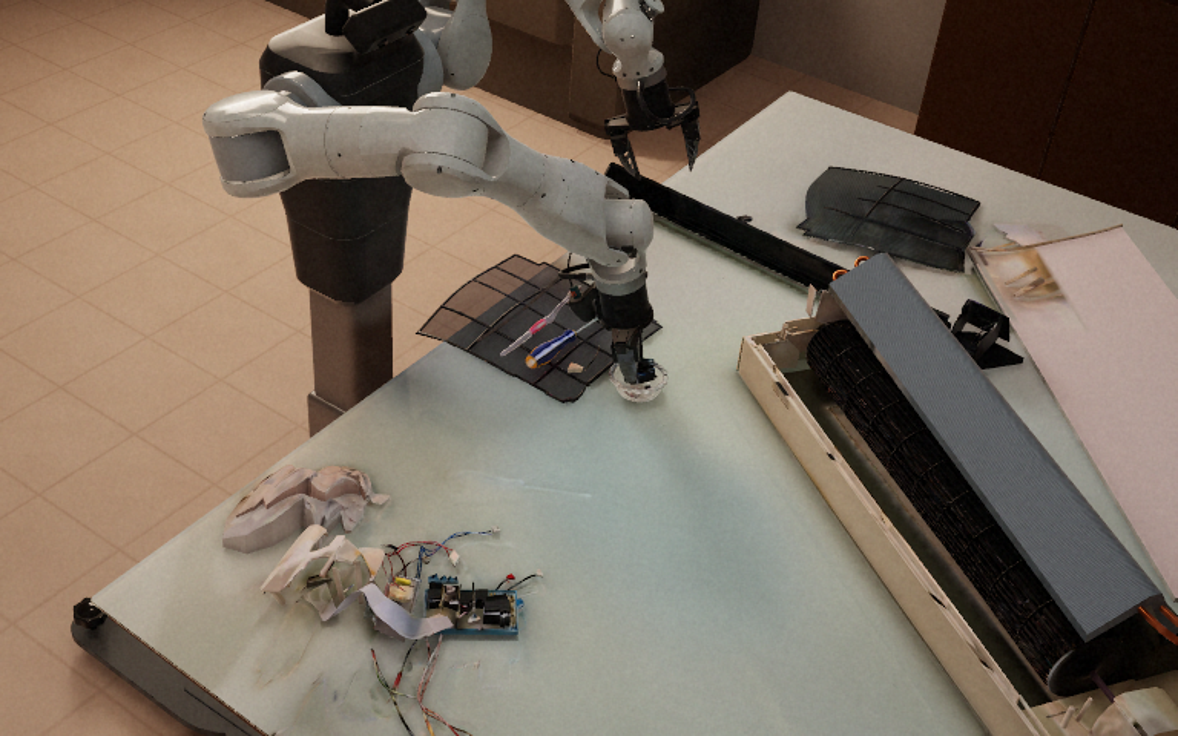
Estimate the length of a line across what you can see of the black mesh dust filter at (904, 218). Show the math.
Actual span ≈ 32.0 cm
Opposite edges: (805, 194), (973, 236)
Span in the image = sqrt((973 - 805)^2 + (236 - 194)^2) = 173 px
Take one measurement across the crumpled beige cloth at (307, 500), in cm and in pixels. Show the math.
Actual span ≈ 19.7 cm
Opposite edges: (227, 517), (371, 488)
Span in the image = sqrt((371 - 227)^2 + (517 - 488)^2) = 147 px
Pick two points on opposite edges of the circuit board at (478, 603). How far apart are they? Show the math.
Actual span ≈ 12.5 cm
Opposite edges: (425, 606), (522, 602)
Span in the image = sqrt((522 - 425)^2 + (606 - 602)^2) = 97 px
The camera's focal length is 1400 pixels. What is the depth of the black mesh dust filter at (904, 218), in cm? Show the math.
Distance from the camera = focal length * actual span / span in the image = 1400 * 32.0 / 173 = 259.0 cm
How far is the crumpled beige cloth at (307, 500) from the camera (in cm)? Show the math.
Distance from the camera = focal length * actual span / span in the image = 1400 * 19.7 / 147 = 187.6 cm
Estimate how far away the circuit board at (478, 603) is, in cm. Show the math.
Distance from the camera = focal length * actual span / span in the image = 1400 * 12.5 / 97 = 180.4 cm
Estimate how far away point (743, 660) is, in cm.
176.2
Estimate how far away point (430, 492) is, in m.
1.96
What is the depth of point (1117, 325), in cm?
235.3
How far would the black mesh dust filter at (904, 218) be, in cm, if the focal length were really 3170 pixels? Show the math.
Distance from the camera = focal length * actual span / span in the image = 3170 * 32.0 / 173 = 586.4 cm
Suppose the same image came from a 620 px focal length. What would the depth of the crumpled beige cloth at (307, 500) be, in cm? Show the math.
Distance from the camera = focal length * actual span / span in the image = 620 * 19.7 / 147 = 83.1 cm
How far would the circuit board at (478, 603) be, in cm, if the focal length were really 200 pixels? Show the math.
Distance from the camera = focal length * actual span / span in the image = 200 * 12.5 / 97 = 25.8 cm
